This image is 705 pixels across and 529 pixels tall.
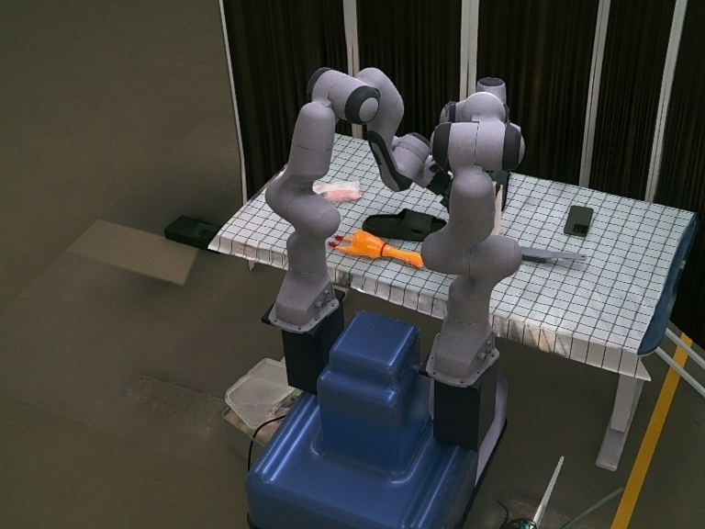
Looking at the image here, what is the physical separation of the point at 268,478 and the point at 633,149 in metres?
1.703

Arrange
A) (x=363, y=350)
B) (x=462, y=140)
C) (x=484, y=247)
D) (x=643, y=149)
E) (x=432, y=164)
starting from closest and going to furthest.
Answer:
(x=462, y=140) → (x=484, y=247) → (x=363, y=350) → (x=432, y=164) → (x=643, y=149)

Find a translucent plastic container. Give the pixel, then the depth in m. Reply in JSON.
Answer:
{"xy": [263, 387], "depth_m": 3.458}

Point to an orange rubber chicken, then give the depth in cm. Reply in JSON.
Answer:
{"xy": [376, 245], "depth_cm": 306.1}

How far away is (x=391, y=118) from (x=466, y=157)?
0.490 m

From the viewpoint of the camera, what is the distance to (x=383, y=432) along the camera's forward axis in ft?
9.091

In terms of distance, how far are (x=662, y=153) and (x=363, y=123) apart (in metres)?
1.207

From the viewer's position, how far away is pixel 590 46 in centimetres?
358.7

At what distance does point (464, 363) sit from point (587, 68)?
59.90 inches

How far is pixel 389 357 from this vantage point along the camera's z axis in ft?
8.900

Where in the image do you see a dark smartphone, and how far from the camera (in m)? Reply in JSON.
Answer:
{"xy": [577, 215], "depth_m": 3.200}

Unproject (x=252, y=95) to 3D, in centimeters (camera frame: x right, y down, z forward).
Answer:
(-37.1, -62.7, 369.2)

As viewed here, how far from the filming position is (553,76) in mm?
3612

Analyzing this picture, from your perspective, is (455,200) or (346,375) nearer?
(455,200)

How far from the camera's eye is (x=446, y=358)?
2645 millimetres

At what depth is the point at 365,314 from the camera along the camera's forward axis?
2.850 m

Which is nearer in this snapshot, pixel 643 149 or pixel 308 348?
pixel 308 348

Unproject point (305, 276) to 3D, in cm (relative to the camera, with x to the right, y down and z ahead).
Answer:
(-13.5, 3.5, 282.3)

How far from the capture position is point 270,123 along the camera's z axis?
148.89 inches

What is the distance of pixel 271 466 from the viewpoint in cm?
291.1

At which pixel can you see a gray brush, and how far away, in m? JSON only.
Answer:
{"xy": [536, 253], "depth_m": 3.026}
